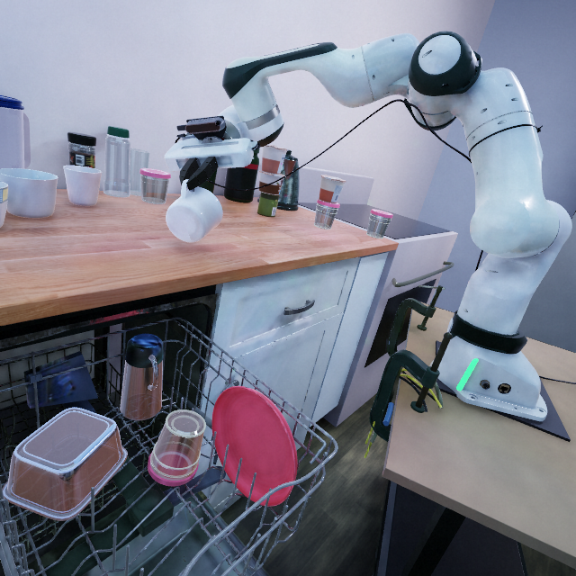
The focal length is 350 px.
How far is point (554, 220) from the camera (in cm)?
59.6
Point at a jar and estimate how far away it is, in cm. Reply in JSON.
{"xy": [184, 464], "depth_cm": 55.6}
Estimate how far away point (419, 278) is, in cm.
149.4
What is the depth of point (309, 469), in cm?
140.5
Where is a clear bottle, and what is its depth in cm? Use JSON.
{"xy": [117, 170], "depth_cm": 101.4}
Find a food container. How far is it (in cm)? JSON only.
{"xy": [39, 463], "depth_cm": 45.8}
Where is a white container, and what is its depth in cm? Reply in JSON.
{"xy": [202, 208], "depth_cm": 70.2}
